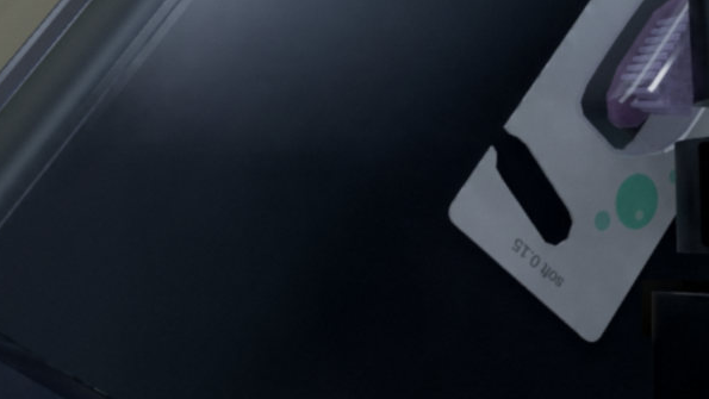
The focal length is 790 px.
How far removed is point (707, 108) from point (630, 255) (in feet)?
0.13

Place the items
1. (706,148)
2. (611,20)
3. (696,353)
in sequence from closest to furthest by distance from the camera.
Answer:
1. (696,353)
2. (706,148)
3. (611,20)

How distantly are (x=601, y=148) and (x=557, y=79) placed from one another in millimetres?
20

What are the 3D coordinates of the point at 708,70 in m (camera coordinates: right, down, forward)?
(0.069, -0.025, 0.154)

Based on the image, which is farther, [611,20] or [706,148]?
[611,20]

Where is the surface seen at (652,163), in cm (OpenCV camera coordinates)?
(7.0, -0.8, 18.4)

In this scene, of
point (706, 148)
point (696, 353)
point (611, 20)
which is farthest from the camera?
point (611, 20)

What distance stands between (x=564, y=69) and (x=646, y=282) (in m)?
0.11

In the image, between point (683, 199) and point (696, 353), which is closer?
point (696, 353)

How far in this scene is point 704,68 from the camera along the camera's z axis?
15.5 cm

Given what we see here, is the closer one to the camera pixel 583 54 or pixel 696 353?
pixel 696 353

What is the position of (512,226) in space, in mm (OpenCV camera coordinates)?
(34, 6, 169)

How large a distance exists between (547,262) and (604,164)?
0.03 m

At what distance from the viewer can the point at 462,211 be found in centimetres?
16.3

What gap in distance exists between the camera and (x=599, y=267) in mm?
181

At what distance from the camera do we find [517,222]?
0.17 meters

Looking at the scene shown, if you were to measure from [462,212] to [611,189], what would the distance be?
40 millimetres

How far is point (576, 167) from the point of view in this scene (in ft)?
0.57

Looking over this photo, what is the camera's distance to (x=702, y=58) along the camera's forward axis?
0.15 meters

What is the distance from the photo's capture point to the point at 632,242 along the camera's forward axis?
0.603 feet

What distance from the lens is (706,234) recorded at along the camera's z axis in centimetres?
15.2

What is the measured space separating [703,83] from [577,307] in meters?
0.06

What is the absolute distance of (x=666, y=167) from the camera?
7.33 inches
